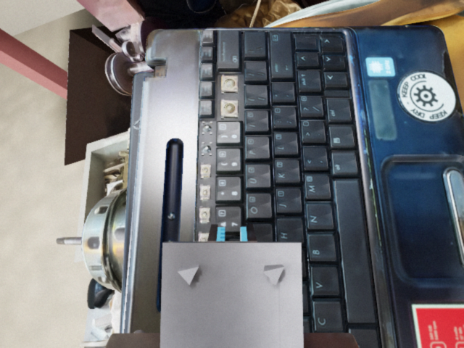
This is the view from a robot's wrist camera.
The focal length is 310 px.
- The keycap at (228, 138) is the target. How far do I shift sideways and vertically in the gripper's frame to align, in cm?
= 0.3 to the left, 4.5 up
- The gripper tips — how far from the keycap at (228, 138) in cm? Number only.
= 6.9
